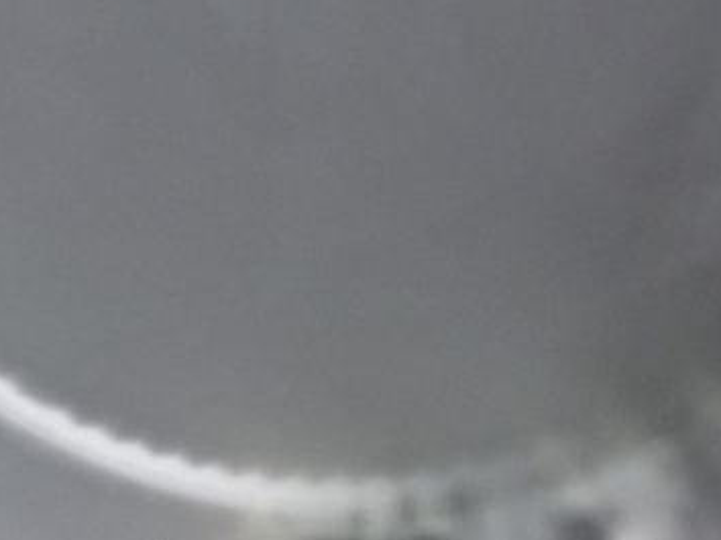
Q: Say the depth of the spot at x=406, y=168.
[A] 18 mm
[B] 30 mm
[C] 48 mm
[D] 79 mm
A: [D]
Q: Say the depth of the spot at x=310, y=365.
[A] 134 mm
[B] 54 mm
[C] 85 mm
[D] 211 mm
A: [C]
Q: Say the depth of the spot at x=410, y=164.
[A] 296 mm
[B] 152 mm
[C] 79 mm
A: [C]
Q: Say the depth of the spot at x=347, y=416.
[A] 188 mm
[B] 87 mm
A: [B]
